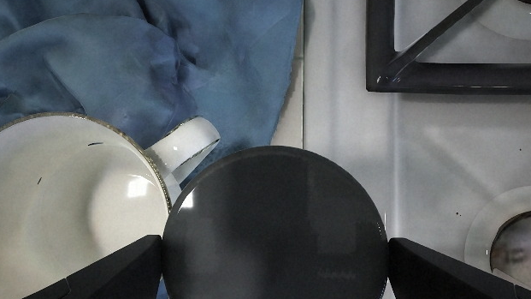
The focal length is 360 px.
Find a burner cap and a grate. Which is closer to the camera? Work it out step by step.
Burner cap: pixel (237, 241), depth ~ 10.6 cm
Grate: pixel (393, 63), depth ~ 23.7 cm
Compare the depths: 10.6 < 23.7
Answer: burner cap
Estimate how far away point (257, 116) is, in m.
0.236
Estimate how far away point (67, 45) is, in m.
0.196
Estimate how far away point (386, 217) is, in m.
0.255
